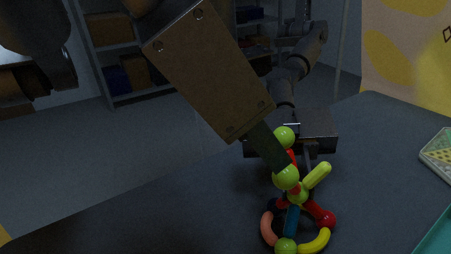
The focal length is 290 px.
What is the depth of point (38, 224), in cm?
148.4
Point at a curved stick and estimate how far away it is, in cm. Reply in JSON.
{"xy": [267, 225], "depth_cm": 47.2}
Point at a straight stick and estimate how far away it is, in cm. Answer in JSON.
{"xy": [291, 214], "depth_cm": 43.2}
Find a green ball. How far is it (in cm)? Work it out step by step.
Location: (282, 252)
Endpoints: (274, 249), (296, 249)
Apparent size = 296 − 274 = 22 px
True size ≈ 3.3 cm
Depth = focal length × true size ÷ apparent size = 290 × 3.3 ÷ 22 = 43.5 cm
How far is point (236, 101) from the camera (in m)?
0.187
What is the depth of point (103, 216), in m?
0.528
